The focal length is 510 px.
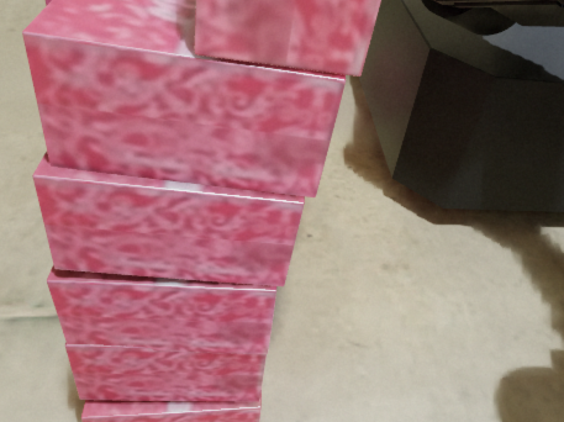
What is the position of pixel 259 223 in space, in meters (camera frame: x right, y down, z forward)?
(-0.012, 0.007, 0.301)

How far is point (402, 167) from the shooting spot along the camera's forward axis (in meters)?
0.716

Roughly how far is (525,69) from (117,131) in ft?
1.673

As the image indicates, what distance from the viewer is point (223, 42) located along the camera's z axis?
22.6 cm

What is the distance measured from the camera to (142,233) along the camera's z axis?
1.008ft

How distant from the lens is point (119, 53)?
0.764 feet

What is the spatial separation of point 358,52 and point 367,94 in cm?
69.1

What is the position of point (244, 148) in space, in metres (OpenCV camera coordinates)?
(-0.019, -0.033, 0.268)

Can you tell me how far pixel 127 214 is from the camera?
0.296m

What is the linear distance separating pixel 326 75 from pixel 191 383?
0.940ft

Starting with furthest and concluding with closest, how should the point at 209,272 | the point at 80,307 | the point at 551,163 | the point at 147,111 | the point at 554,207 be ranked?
the point at 554,207, the point at 551,163, the point at 80,307, the point at 209,272, the point at 147,111

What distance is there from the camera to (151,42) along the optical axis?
0.236 meters

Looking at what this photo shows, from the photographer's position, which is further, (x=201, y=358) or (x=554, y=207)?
(x=554, y=207)

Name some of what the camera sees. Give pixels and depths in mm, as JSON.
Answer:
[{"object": "red box", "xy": [206, 378], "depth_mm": 421}]

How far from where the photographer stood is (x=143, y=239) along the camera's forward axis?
31.1 cm

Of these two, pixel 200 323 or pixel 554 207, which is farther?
pixel 554 207

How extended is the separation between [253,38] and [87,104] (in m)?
0.088

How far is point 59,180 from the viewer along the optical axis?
0.913ft
